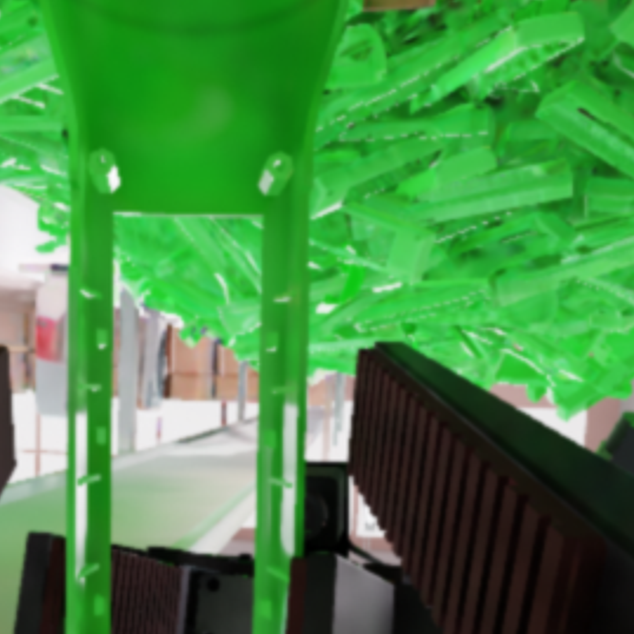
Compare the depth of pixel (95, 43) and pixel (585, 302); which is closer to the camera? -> pixel (95, 43)
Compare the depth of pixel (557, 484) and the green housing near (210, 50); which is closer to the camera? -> pixel (557, 484)
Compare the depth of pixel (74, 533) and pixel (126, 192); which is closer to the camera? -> pixel (74, 533)
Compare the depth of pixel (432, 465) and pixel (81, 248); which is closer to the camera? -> pixel (432, 465)
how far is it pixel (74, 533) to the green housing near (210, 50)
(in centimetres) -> 9.9
